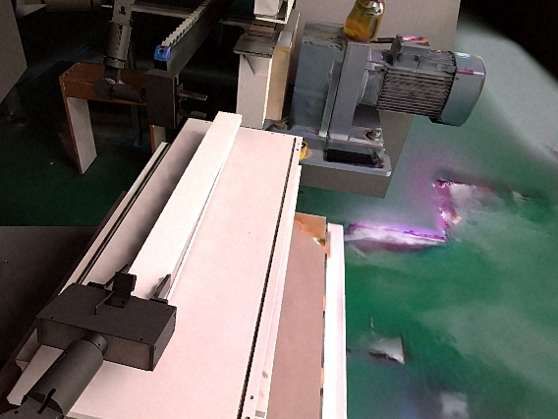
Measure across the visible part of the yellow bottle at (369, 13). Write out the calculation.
Real size ≈ 10.5 cm
Endpoints: (351, 8), (381, 17)
Apparent size = √((381 - 351)² + (17 - 8)²) = 31 px
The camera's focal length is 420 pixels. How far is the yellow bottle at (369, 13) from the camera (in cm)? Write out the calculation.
Depth = focal length × real size / apparent size = 420 × 10.5 / 31 = 142.3 cm
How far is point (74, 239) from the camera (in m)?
1.493
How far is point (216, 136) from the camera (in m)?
1.006
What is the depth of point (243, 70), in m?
1.477
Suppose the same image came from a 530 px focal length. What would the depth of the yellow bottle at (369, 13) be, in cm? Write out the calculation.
Depth = focal length × real size / apparent size = 530 × 10.5 / 31 = 179.5 cm
